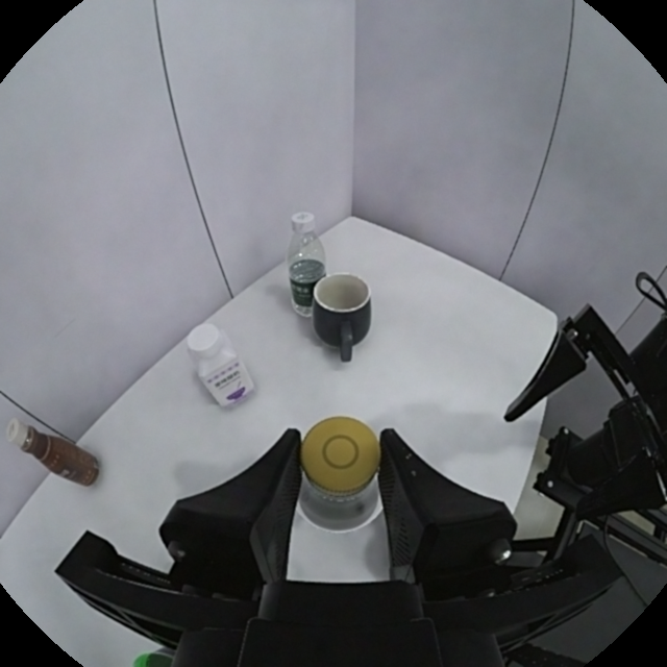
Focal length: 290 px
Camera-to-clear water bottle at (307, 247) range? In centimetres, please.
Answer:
roughly 38.2 cm
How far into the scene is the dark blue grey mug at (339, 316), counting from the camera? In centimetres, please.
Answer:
roughly 38.1 cm
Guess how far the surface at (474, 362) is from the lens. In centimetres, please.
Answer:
roughly 42.5 cm
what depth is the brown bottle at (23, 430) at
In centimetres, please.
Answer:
roughly 18.0 cm
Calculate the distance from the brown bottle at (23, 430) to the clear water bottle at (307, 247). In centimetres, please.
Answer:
roughly 45.3 cm
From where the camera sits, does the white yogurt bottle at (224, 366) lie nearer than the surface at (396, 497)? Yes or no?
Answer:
no
